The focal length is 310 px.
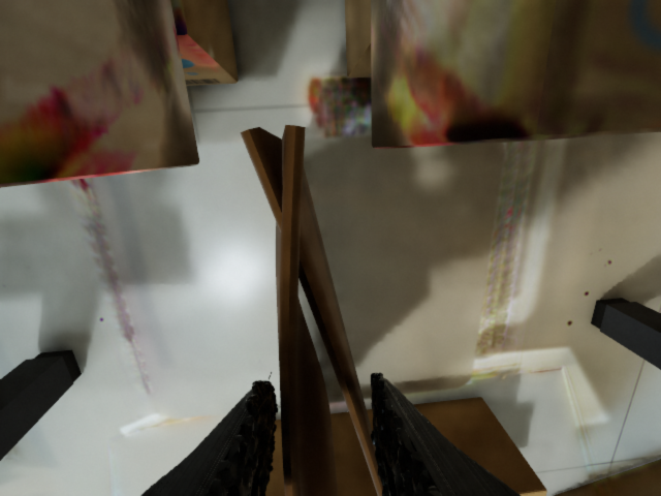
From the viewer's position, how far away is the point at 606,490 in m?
0.542

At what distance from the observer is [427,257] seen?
0.391m

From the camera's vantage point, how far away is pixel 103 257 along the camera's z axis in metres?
0.357

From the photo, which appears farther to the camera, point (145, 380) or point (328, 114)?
point (145, 380)

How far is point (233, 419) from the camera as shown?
67 mm

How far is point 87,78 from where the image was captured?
0.316 feet

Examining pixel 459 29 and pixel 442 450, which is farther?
pixel 459 29

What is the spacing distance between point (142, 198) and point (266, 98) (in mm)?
175

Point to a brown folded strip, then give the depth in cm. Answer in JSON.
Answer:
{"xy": [296, 222], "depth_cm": 6.6}

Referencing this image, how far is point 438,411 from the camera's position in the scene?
45.0cm

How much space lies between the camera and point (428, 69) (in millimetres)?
104

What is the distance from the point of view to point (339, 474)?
373mm

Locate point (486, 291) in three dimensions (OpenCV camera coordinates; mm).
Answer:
(210, 59, 415)

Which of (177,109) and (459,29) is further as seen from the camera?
(177,109)

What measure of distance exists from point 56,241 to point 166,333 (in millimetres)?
160

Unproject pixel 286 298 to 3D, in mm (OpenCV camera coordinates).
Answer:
(-10, 11, 69)

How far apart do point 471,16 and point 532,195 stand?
1.206 feet
